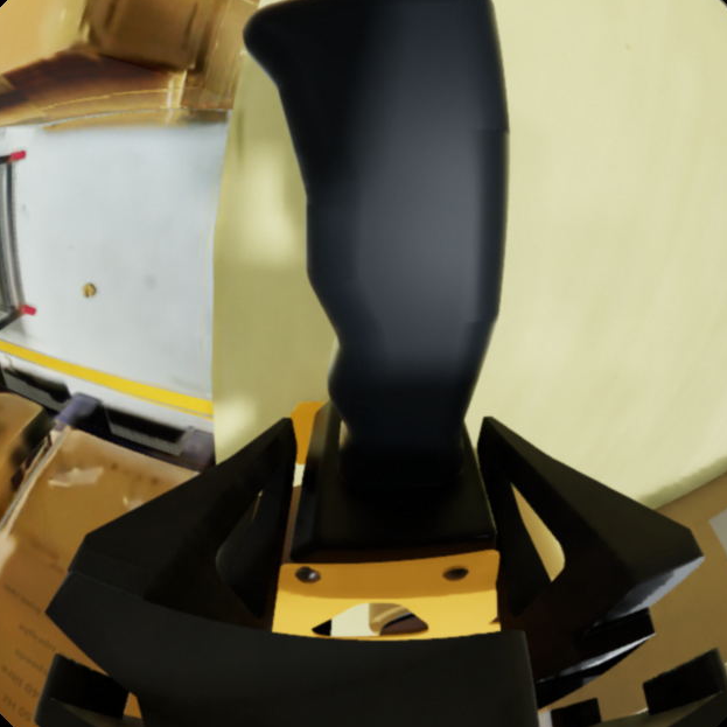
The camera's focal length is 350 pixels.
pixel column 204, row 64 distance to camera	29.3 centimeters
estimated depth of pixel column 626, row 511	4.7 centimeters
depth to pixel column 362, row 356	6.6 centimeters
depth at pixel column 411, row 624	11.8 centimeters
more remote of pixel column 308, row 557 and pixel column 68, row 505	Pixel column 68, row 505
